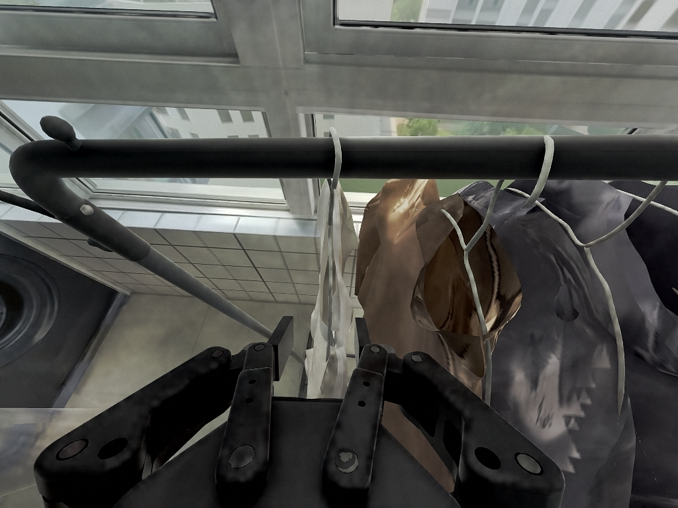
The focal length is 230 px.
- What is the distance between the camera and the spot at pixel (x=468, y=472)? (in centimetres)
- 6.0 centimetres
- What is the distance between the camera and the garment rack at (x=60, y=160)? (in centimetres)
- 13.7 centimetres
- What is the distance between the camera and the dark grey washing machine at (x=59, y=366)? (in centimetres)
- 111.9 centimetres
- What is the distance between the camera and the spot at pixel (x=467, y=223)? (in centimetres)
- 23.6 centimetres
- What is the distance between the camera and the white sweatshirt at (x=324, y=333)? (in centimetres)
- 21.2 centimetres
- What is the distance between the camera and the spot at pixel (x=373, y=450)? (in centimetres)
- 6.0 centimetres
